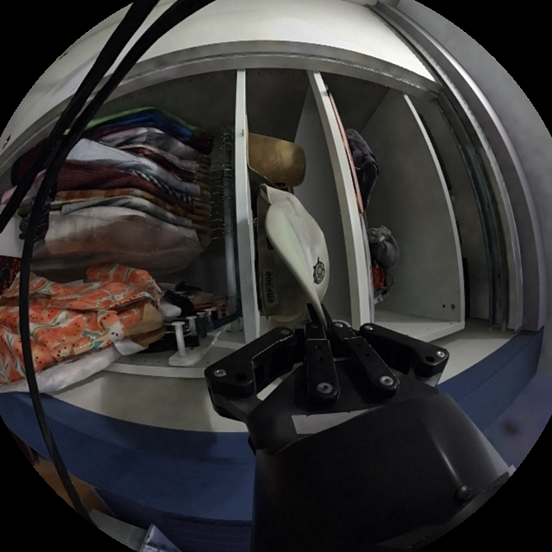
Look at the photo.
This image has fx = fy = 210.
**Question:** Looking at this photo, would you say pixel (398, 216) is nearer to the camera than pixel (379, 61)? Reply YES or NO.
**Answer:** NO

**Question:** Is the plaid shirt at (79, 197) further away from the camera than the white shirt at (92, 364)? Reply YES or NO.
**Answer:** YES

**Question:** I want the one farther from the camera, the beige cap at (287, 284) or pixel (386, 219).
**Answer:** Farther: pixel (386, 219)

**Question:** How far from the camera would you say pixel (217, 210) is?
**Answer:** Approximately 919 mm.

